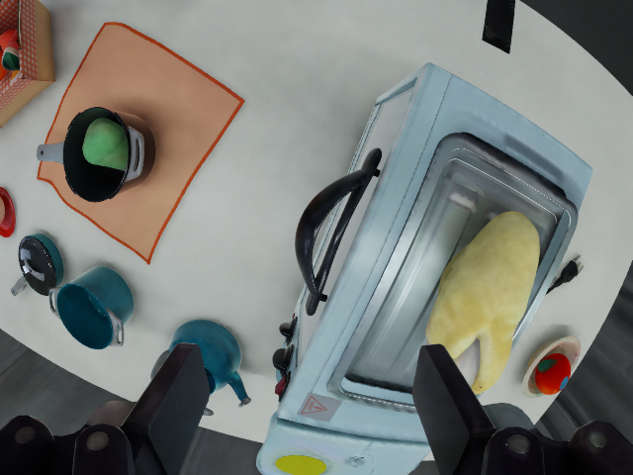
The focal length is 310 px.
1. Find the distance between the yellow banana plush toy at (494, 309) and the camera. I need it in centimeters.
16.4 centimeters.
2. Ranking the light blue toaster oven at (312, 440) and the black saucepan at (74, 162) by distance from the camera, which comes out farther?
The black saucepan is the farther one.
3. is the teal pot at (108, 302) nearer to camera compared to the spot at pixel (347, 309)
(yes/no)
no
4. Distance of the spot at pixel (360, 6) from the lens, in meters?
That's 0.328 meters.
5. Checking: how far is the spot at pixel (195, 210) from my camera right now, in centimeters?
Maybe 40.4 centimeters.
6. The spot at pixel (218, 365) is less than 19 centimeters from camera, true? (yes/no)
no
